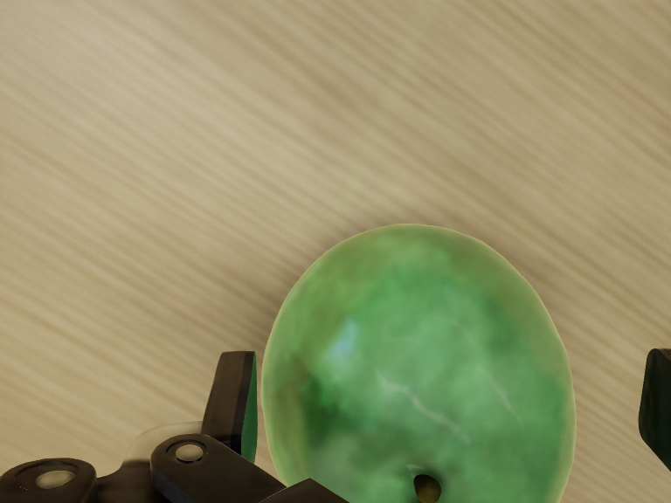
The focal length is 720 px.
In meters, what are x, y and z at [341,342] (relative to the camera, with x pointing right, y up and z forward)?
(0.001, -0.019, 0.151)

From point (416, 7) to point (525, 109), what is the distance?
0.042 m

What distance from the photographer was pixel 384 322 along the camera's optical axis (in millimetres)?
149

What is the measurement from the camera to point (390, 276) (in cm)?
15.5

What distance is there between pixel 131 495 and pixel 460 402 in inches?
2.58

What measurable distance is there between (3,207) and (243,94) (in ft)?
0.248

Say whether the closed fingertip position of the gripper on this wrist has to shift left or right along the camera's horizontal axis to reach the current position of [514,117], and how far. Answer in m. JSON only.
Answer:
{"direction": "right", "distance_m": 0.026}

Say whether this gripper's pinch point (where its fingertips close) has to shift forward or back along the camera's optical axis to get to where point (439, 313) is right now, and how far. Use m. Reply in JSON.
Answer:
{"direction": "back", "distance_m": 0.022}

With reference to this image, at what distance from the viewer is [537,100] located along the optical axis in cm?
20.4

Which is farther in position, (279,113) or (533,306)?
(279,113)

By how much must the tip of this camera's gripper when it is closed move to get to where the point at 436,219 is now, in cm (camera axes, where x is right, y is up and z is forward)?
(0.5, 3.6, 4.1)

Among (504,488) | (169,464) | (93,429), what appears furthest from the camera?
(93,429)

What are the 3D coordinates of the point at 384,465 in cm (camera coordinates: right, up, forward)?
(1.0, -4.4, 14.6)

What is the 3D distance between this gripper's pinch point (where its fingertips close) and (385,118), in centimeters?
7.3

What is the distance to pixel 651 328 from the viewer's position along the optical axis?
223mm

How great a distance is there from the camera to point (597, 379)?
22.6 centimetres

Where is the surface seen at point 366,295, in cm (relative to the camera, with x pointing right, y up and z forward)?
(0.7, -0.9, 15.4)

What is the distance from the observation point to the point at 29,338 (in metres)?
0.213

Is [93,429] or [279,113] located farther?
[93,429]

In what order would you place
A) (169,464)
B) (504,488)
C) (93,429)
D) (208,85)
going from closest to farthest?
(169,464) → (504,488) → (208,85) → (93,429)

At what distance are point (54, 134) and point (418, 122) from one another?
0.102 m

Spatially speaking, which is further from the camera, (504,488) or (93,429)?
(93,429)

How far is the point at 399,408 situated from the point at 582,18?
0.124 meters

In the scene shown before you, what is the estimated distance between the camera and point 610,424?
23.0 centimetres

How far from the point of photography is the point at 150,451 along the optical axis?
0.387 ft

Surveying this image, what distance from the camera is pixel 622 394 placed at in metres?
0.228

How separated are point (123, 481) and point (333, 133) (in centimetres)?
12.0
